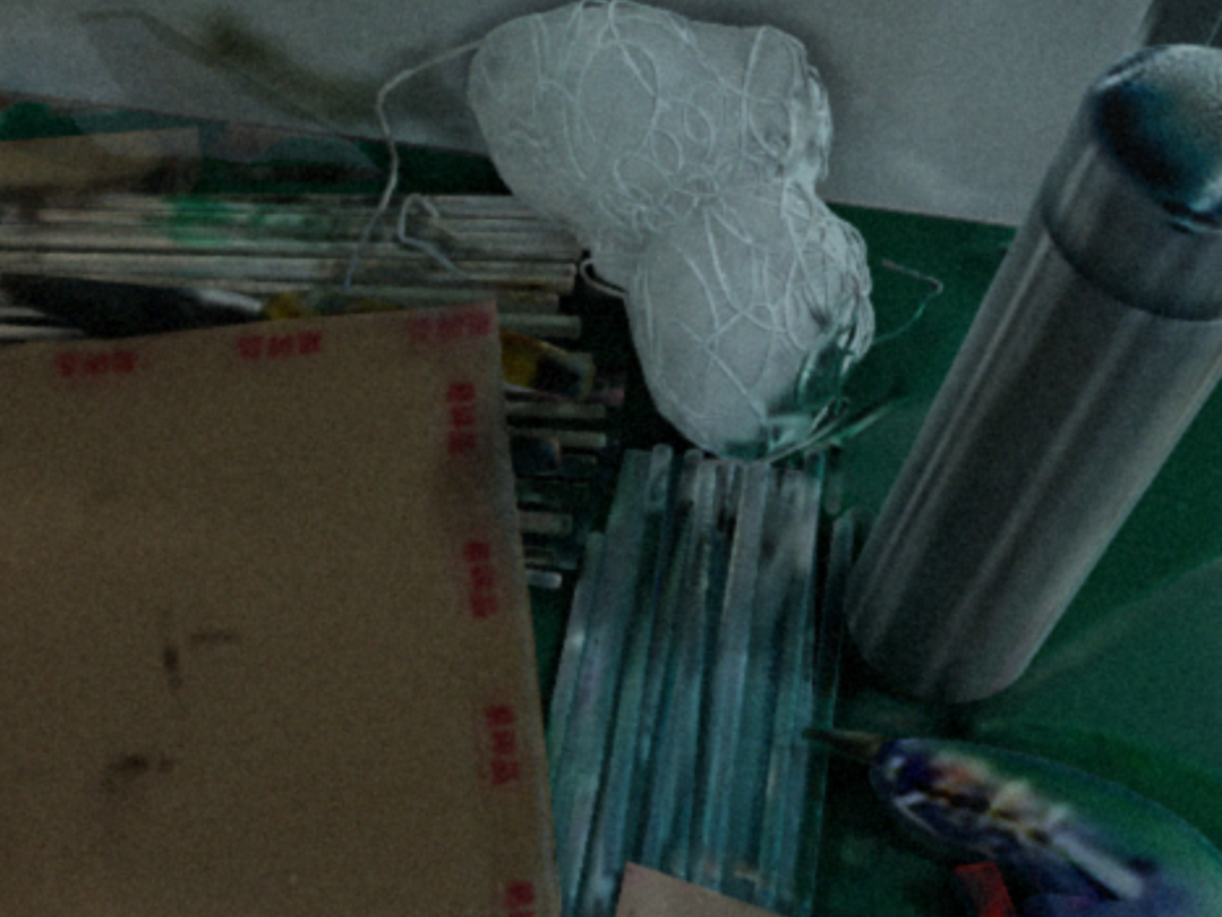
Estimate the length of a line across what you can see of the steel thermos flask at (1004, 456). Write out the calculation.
Real size ≈ 6.2 cm
Edges: (929, 411), (1119, 525)
Size in the image = sqrt((1119 - 929)^2 + (525 - 411)^2) = 222 px
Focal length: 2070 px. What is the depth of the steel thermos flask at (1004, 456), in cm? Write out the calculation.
Depth = focal length * real size / size in the image = 2070 * 6.2 / 222 = 57.8 cm
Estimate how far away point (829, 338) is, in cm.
68.5
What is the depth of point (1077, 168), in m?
0.498
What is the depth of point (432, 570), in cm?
65.1
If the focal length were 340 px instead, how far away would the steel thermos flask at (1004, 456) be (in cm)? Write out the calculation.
Depth = focal length * real size / size in the image = 340 * 6.2 / 222 = 9.5 cm
